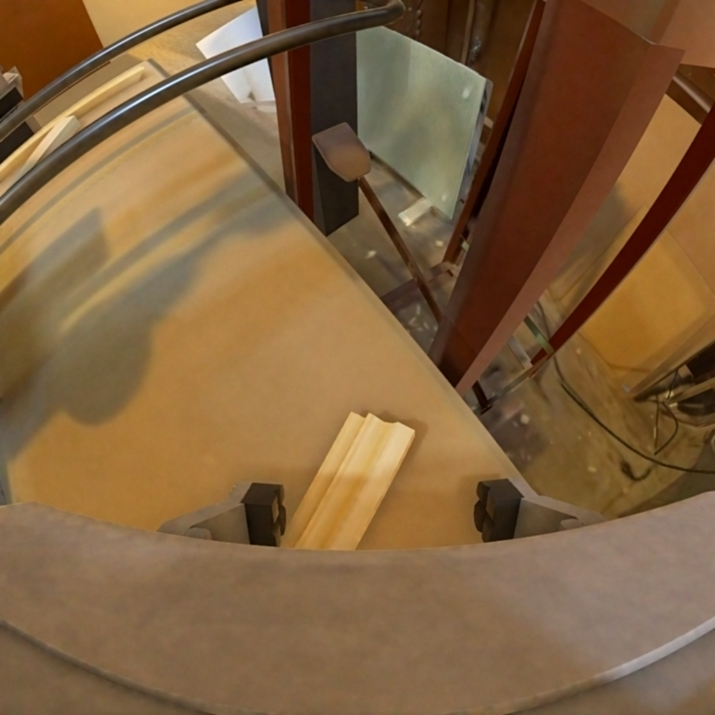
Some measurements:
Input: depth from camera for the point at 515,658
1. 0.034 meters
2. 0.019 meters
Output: 1
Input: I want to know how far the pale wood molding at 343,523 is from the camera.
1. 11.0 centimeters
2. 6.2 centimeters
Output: 1
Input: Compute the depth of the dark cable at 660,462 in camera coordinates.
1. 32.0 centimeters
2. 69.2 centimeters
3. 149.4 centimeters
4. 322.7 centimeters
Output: 2
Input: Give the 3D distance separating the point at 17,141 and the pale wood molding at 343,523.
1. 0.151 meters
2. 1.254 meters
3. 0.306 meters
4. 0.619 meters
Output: 4
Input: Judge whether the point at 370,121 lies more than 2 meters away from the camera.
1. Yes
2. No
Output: 2
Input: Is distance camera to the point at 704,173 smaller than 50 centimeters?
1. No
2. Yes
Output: 2
